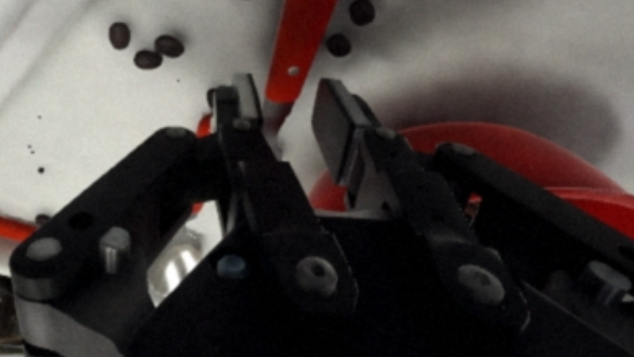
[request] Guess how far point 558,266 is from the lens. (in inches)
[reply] 4.7 inches.
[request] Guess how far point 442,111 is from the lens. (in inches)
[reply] 8.8 inches.
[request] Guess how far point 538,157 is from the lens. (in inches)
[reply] 7.6 inches.
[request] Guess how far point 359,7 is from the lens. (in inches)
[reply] 6.1 inches.
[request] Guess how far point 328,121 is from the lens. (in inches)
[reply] 6.3 inches.
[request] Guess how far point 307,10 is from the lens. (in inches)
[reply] 5.7 inches.
